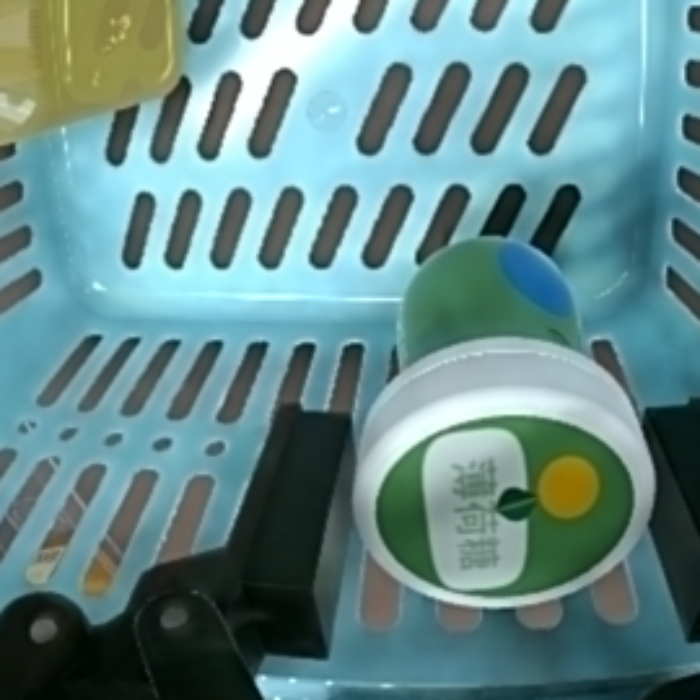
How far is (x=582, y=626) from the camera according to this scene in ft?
0.443

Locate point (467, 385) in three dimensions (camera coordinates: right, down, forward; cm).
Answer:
(1.8, 0.6, 9.8)

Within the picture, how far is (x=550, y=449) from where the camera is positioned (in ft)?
0.322

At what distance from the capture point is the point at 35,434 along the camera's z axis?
21.0 cm

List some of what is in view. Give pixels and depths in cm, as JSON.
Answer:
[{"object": "juice bottle", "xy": [112, 16], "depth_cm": 16.6}, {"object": "green bottle", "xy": [496, 356], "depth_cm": 10.3}]

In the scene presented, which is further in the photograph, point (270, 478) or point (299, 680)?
point (299, 680)

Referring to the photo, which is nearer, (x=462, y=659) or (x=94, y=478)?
(x=462, y=659)

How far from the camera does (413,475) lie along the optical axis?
105mm

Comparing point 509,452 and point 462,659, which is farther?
point 462,659

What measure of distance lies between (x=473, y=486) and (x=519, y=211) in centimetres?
16.2

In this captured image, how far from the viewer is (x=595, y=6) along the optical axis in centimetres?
19.2

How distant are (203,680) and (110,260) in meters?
0.237

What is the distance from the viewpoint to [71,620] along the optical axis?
0.250 feet

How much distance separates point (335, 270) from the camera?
25.9cm

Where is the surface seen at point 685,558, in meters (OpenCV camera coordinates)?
(0.053, 0.036, 0.090)

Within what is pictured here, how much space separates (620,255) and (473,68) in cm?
9.7

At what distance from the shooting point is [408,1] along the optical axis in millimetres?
202

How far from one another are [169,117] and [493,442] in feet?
0.664
